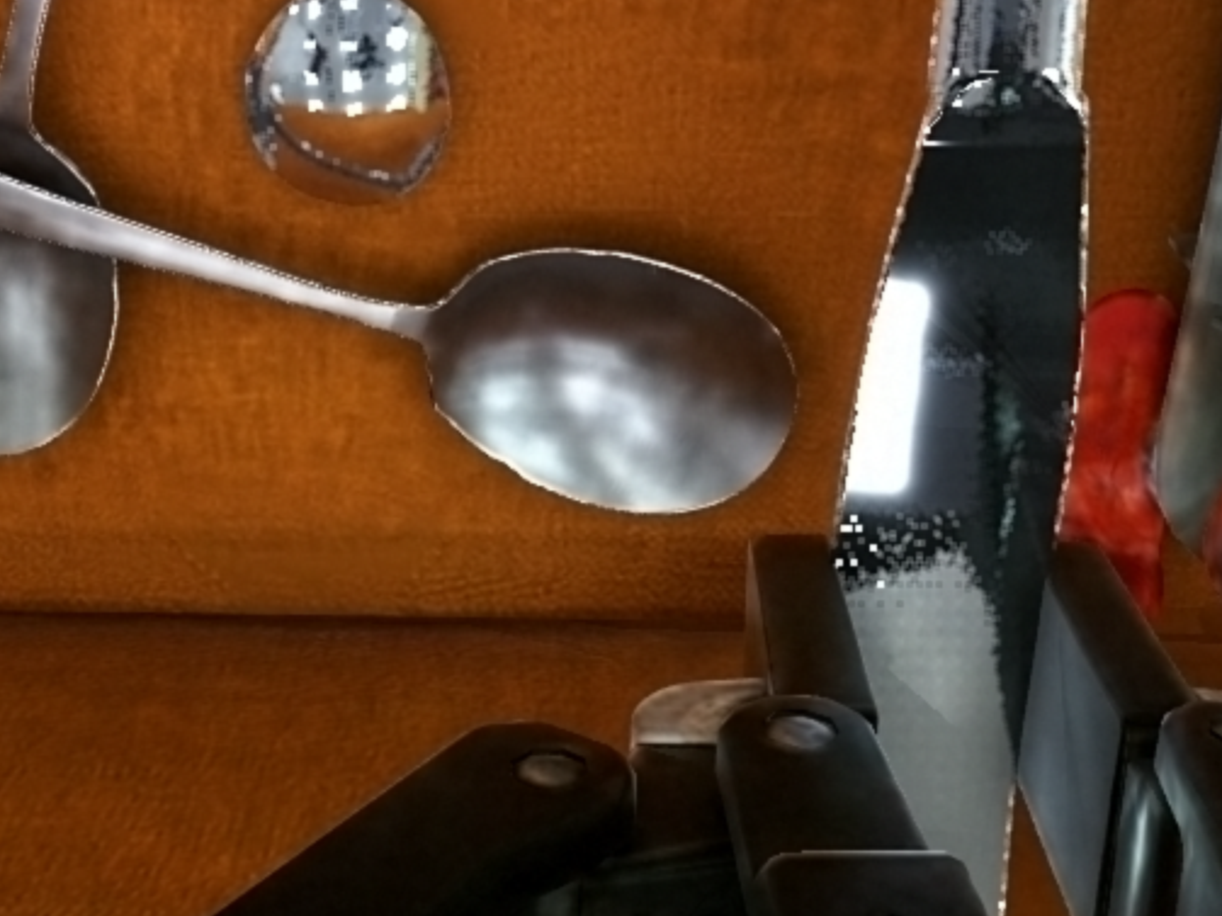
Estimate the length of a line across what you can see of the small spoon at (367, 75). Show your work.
True size ≈ 4.3 cm
Edge pixels: (250, 130), (436, 43)
Size in the image = sqrt((436 - 250)^2 + (130 - 43)^2) = 205 px
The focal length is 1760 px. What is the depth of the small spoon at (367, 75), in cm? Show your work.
Depth = focal length * true size / size in the image = 1760 * 4.3 / 205 = 36.9 cm
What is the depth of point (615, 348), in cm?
38.3
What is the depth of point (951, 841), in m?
0.170
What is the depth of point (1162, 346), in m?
0.378
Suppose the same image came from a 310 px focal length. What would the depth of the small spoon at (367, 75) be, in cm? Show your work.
Depth = focal length * true size / size in the image = 310 * 4.3 / 205 = 6.5 cm
